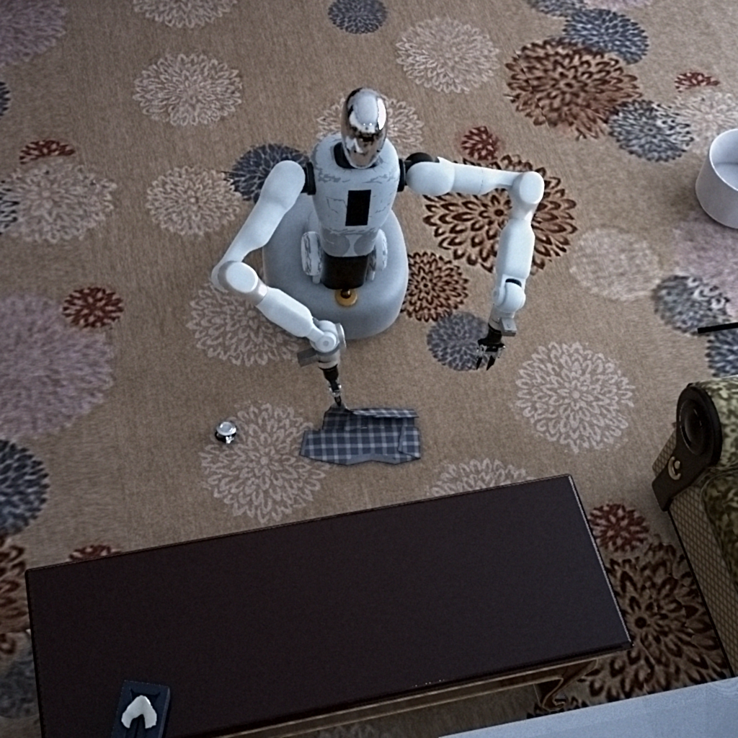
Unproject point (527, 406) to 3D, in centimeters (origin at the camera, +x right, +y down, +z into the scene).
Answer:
(55.1, 13.1, 425.8)

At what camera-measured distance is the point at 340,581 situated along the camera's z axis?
3.330m

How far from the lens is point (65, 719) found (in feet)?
10.021

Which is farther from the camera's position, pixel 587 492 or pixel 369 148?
pixel 587 492

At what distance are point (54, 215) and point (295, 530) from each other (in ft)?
5.804

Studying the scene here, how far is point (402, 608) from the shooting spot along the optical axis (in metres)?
3.306

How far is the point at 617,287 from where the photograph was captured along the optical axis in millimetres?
4587

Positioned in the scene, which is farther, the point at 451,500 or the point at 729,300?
the point at 729,300

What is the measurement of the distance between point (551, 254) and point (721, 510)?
54.48 inches

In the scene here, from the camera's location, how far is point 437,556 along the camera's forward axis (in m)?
3.401

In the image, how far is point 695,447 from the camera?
3691mm

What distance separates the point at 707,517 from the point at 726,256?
1418mm

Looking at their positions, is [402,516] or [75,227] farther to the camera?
[75,227]

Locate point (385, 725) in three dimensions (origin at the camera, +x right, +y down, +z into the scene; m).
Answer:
(0.050, 1.046, 3.602)

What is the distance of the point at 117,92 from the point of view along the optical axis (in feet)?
15.958

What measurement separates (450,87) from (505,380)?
1.431 meters

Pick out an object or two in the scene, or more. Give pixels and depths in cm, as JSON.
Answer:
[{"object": "blue tissue box", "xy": [140, 715], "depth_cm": 307.9}, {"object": "coffee table", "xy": [347, 623], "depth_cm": 326.7}]

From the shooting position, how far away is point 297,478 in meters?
4.014
